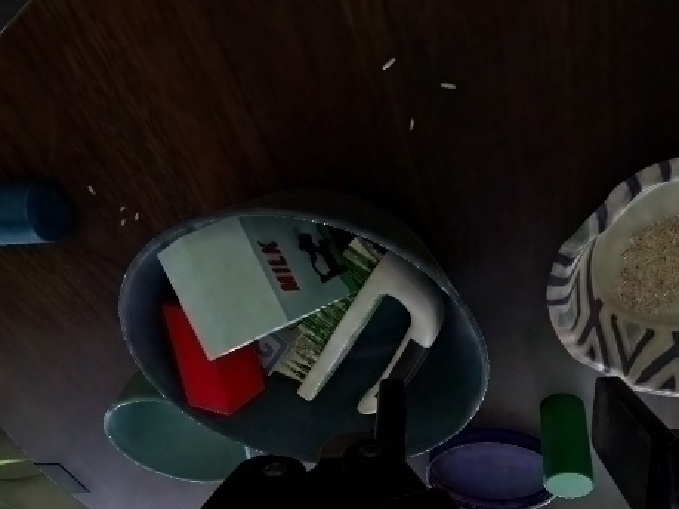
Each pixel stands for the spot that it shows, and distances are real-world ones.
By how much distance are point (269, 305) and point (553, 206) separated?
0.143 m

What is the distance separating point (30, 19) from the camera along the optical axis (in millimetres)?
279

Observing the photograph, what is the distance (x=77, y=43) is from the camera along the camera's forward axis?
28.0 centimetres

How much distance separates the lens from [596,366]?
0.285 meters

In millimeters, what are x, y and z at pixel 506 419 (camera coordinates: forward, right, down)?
(382, 116, 114)

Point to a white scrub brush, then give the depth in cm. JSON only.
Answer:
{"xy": [327, 321], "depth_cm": 31.0}

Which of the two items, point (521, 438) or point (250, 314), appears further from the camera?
point (521, 438)

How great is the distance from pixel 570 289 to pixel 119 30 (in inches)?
9.00

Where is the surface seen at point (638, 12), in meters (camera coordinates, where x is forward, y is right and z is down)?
(0.218, 0.114, -0.092)

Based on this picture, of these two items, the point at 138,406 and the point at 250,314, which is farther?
the point at 138,406

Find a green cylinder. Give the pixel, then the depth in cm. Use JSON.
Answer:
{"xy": [565, 480], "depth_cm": 31.5}

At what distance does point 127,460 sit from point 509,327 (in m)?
0.360

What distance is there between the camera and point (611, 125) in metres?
0.245

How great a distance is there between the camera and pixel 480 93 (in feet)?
0.823

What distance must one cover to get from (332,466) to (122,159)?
23.9 centimetres

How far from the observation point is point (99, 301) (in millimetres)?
387

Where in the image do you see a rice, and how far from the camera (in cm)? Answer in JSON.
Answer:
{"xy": [659, 278], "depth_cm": 28.1}

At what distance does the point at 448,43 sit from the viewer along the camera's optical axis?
0.242 meters

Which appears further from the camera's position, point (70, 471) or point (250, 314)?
point (70, 471)

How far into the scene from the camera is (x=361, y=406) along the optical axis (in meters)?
0.325
